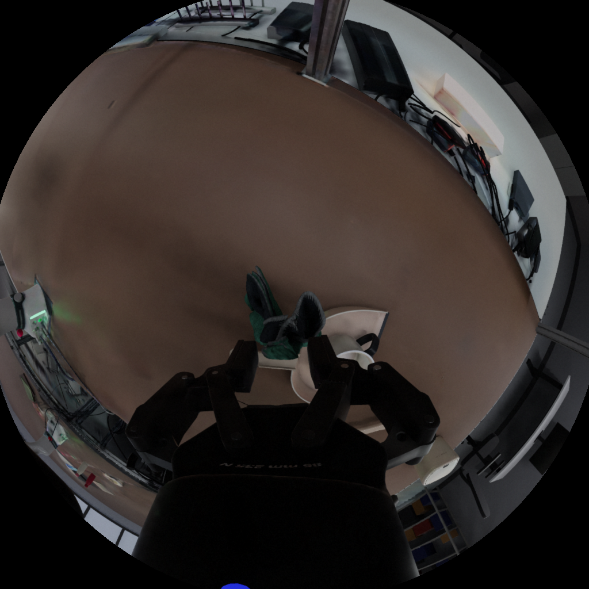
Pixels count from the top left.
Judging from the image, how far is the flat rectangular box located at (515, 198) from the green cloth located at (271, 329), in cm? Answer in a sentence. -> Measured point to point, the flat rectangular box located at (515, 198) and the green cloth located at (271, 329) are 77 cm apart.
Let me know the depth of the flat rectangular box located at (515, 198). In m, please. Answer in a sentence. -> From the viewpoint of this photo, the flat rectangular box located at (515, 198) is 0.34 m away.
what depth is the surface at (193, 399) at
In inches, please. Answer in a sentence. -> In camera coordinates, the surface at (193, 399) has a depth of 4 in.
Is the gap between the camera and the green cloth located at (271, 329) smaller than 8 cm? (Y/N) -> N
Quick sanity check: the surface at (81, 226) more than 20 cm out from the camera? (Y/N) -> Y
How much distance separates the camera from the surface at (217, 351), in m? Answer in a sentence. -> The distance between the lens and the surface at (217, 351) is 0.41 m.
